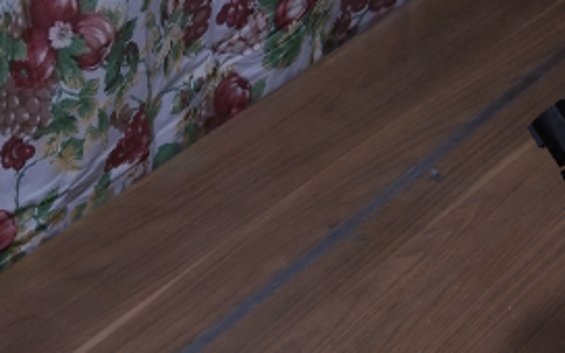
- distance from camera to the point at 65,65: 2.41 meters.
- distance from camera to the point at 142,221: 2.52 meters.
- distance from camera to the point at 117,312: 2.37 meters.
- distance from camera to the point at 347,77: 2.80 meters.
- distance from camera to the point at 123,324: 2.35 meters.
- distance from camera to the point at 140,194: 2.57 meters.
